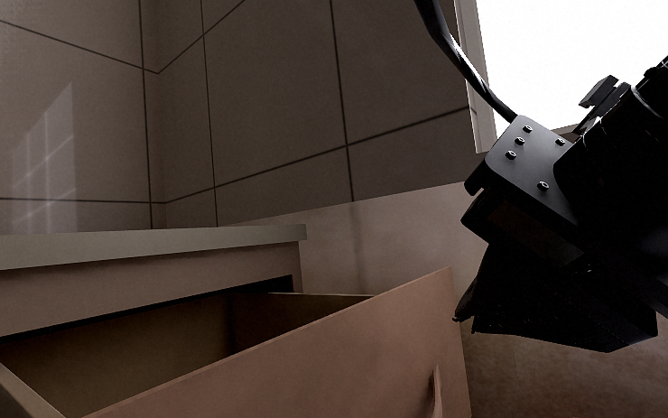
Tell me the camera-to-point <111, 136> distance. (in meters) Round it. 0.77 m
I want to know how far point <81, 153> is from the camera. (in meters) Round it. 0.71 m
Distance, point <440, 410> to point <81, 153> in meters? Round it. 0.85 m
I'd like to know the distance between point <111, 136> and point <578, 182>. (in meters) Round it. 0.92 m
